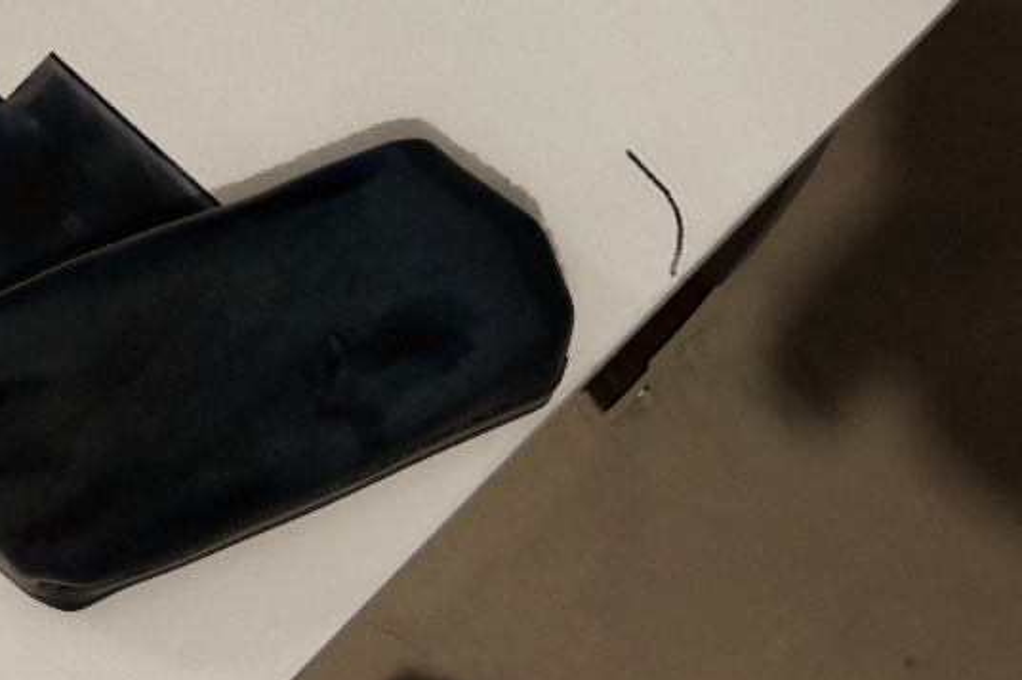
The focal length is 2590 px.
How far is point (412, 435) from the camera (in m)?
0.804
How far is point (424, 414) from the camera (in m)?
0.798
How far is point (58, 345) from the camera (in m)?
0.800
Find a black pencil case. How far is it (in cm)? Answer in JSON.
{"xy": [153, 381], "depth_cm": 79.9}
